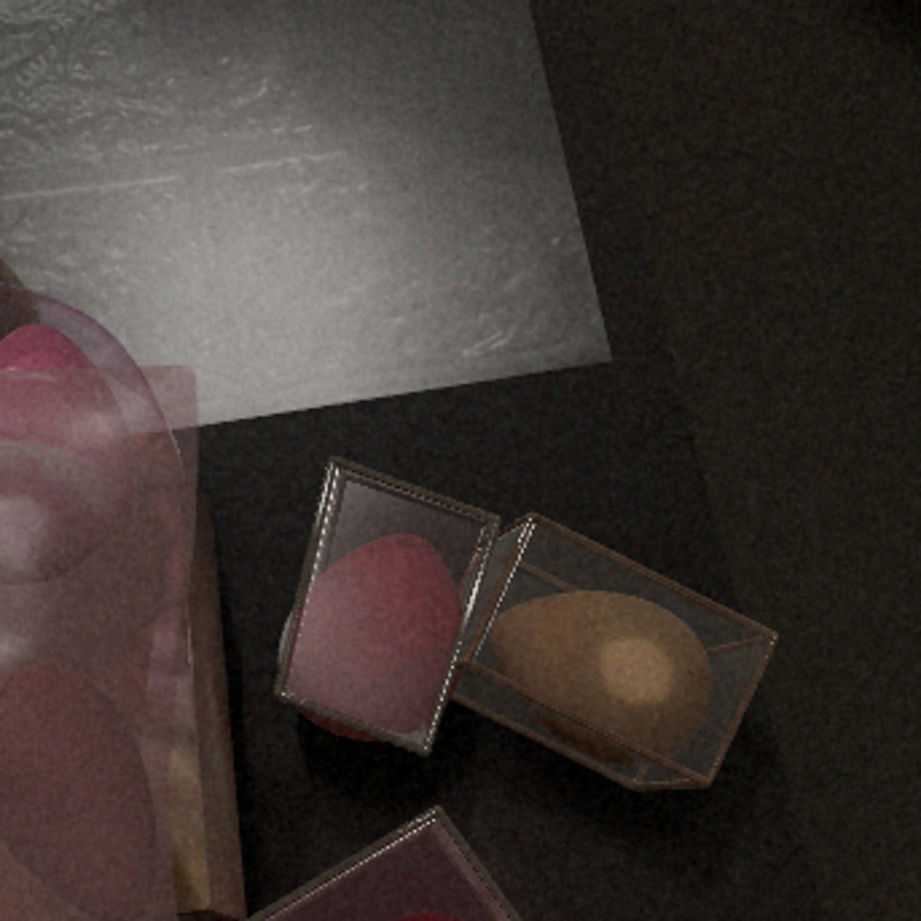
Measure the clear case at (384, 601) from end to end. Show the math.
Actual size ~ 6.4 cm
Edge pixels: (348, 738), (415, 486)
Size in the image = sqrt((415 - 348)**2 + (738 - 486)**2) = 261 px
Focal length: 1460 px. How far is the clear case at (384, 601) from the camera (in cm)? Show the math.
Distance from the camera = focal length * actual size / size in the image = 1460 * 6.4 / 261 = 35.8 cm
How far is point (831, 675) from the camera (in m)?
1.165
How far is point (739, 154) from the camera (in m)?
1.310
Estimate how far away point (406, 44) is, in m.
0.457
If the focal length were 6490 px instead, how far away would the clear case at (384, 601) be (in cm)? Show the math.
Distance from the camera = focal length * actual size / size in the image = 6490 * 6.4 / 261 = 159.1 cm
